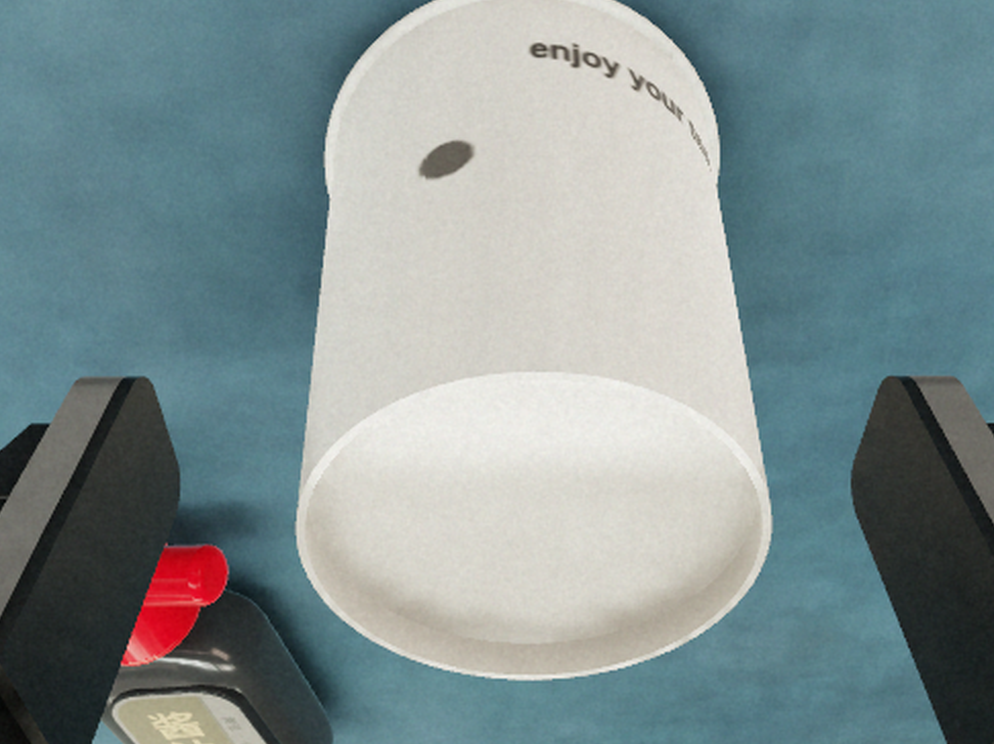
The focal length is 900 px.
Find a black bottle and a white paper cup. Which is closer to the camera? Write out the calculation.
Black bottle: at (226, 734), depth ≈ 23.7 cm
White paper cup: at (506, 209), depth ≈ 10.5 cm
Compare the depths: 10.5 < 23.7
Closer to the camera: white paper cup
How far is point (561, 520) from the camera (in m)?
0.11
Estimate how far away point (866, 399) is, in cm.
20.7
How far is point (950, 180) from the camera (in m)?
0.17
